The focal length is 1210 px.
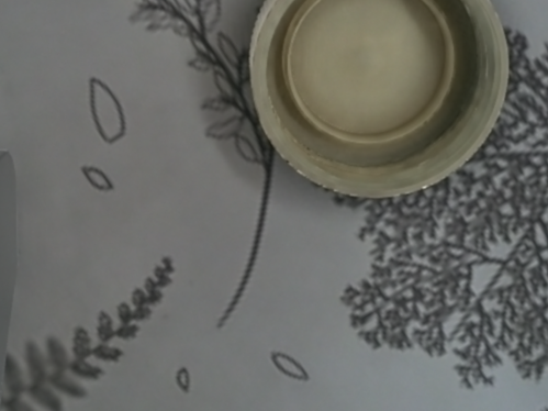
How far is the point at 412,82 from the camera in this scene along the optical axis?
0.16 metres

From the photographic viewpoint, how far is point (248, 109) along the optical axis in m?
0.16

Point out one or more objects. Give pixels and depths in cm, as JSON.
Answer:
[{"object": "cream bottle cap", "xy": [332, 55], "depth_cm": 15.7}]

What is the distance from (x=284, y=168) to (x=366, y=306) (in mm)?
23

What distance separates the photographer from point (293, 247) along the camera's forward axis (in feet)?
0.54

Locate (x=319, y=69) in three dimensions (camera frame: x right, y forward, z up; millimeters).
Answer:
(6, 157, 18)

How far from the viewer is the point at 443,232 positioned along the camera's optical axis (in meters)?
0.17

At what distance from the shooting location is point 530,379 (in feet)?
0.56

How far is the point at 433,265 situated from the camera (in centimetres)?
16.7

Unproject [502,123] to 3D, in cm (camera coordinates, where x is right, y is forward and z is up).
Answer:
(3.0, 16.2, 1.1)

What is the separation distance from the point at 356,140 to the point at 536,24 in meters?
0.03

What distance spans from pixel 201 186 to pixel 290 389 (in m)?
0.03

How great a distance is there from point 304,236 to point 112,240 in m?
0.03

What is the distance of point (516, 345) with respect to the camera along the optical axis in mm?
171

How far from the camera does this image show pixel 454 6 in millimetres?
156
